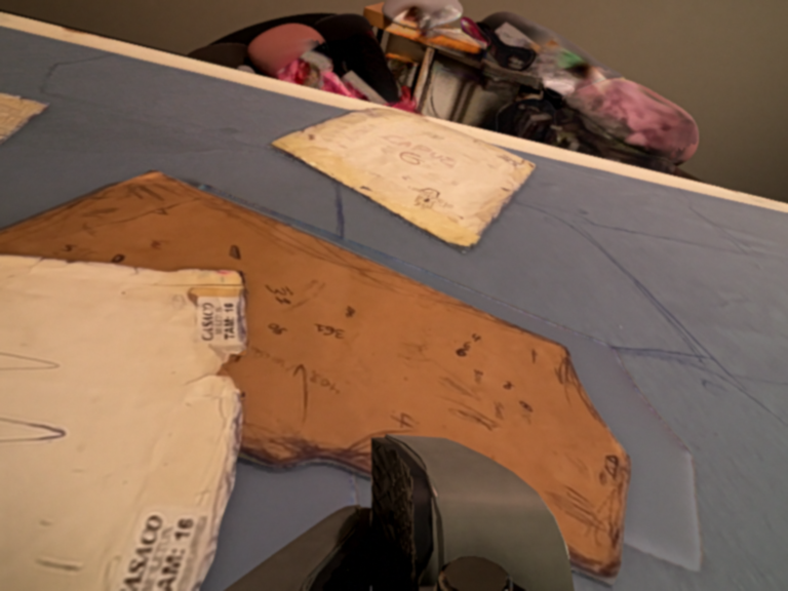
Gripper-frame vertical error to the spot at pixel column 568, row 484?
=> down: 5.1 centimeters
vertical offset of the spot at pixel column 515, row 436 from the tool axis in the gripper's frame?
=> down: 3.4 centimeters
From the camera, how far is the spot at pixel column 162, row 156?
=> roughly 38.1 centimeters
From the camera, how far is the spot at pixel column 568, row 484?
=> roughly 23.4 centimeters
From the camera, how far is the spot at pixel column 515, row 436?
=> roughly 24.8 centimeters
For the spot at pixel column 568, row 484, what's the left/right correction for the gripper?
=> right: 8.9 centimeters
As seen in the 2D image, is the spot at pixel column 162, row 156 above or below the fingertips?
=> above
